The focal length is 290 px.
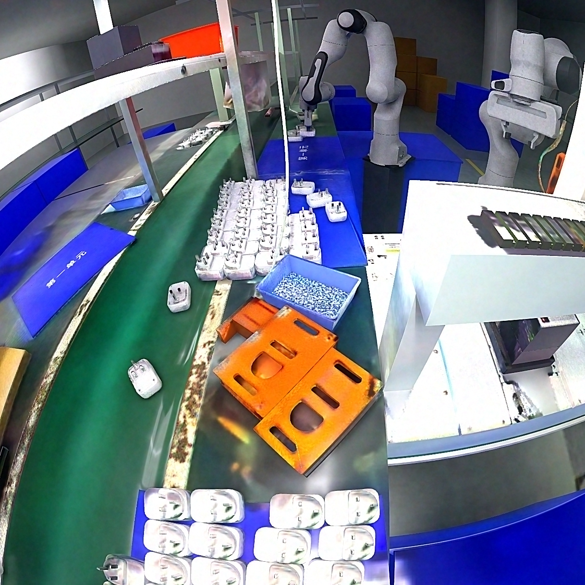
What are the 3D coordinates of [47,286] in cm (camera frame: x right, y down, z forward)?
(-92.0, -2.3, 83.7)

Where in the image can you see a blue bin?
[309, 267]

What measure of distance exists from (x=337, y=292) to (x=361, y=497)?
438 mm

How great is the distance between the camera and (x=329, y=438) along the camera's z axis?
39.7cm

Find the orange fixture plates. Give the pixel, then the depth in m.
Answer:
[278,370], 0.541 m

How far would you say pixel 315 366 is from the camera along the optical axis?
1.595 ft

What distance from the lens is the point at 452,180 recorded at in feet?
4.294

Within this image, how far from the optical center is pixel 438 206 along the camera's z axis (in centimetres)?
27.2

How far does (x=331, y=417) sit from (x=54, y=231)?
160.0 cm

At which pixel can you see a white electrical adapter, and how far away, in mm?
(334, 215), 852 mm

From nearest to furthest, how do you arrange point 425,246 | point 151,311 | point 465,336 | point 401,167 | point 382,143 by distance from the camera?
point 425,246 < point 465,336 < point 151,311 < point 382,143 < point 401,167

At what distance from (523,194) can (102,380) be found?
0.871 m

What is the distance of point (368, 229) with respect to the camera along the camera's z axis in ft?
4.772

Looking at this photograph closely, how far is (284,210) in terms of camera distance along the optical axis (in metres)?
0.590

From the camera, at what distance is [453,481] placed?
90.9cm

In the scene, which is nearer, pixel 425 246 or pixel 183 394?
pixel 425 246

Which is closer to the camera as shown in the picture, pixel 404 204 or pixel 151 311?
pixel 151 311

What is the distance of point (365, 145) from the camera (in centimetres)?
139.8

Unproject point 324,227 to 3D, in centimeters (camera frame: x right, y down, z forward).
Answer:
(9.5, -19.3, 85.9)

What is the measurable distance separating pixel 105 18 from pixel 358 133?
1.461 meters
